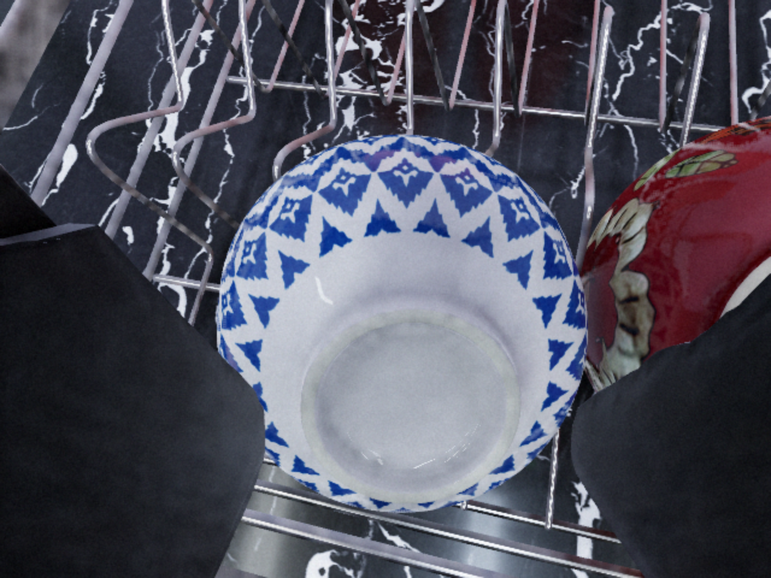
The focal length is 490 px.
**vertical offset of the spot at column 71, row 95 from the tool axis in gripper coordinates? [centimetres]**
7.6 up

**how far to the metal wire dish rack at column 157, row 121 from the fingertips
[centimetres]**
17.8

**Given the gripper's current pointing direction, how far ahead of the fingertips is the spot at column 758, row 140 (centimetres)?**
4.1

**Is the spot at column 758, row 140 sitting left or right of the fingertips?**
right

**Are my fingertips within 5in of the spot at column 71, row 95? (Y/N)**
N

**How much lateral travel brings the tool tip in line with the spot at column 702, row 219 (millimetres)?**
67 to the right

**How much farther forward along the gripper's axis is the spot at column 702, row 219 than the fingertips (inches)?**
1.2

